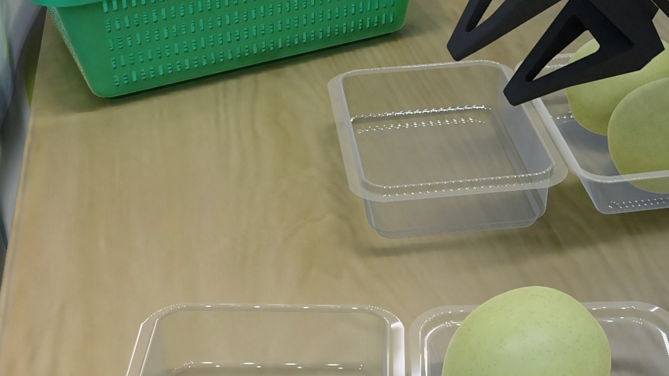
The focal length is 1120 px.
1. Is the point at (563, 242) nearer the camera than the point at (409, 28) is?
yes
2. What is the distance between the camera and the point at (76, 354)? Measure in centimeters.
Approximately 62.9 centimeters.
3. What distance separates the point at (76, 354) from the point at (131, 55)? Measure in centimeters.
About 39.3 centimeters, straight-line.
4. What's the camera's distance to the point at (480, 263)? Measure in centimeters.
Around 67.8 centimeters.
5. what's the real distance the point at (480, 263) to the point at (563, 242)
Measure in centimeters.
Straight line: 5.6 centimeters.
6. Depth to the point at (300, 248), please. Measure in centimeters.
Depth: 70.4 centimeters.
7. Report the depth value at the point at (638, 287). Measure in centimeters.
Estimated at 64.8 centimeters.
8. Is the point at (131, 55) out past 210 centimeters from the camera?
no
